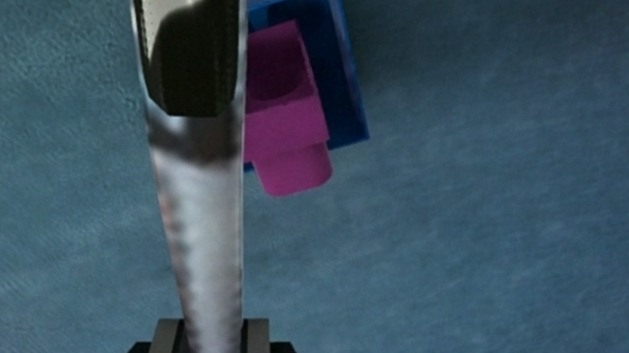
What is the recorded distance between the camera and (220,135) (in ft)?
0.264

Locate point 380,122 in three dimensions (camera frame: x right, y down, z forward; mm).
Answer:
(33, -28, 250)

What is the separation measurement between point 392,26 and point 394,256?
142mm

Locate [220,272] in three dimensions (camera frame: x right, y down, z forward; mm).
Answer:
(-20, 20, 96)

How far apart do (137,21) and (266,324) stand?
0.073 m

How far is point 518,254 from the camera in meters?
0.308

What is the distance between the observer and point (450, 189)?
0.908ft

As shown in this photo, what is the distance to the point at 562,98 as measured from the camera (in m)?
0.254

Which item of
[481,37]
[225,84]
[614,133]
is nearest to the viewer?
[225,84]

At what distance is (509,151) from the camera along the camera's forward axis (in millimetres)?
268

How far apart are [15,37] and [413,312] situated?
0.944 ft

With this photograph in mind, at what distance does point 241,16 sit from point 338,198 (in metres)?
0.206

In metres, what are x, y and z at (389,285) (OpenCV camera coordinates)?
(0.048, 0.072, 0.311)

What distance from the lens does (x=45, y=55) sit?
0.213 meters

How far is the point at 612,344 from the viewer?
362mm

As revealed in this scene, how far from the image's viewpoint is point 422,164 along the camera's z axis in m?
0.266

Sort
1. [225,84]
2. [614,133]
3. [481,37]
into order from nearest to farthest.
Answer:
[225,84] < [481,37] < [614,133]

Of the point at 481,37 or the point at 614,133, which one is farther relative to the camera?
the point at 614,133

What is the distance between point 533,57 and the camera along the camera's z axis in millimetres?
241

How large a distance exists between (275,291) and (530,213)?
6.45 inches

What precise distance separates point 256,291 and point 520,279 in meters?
0.173
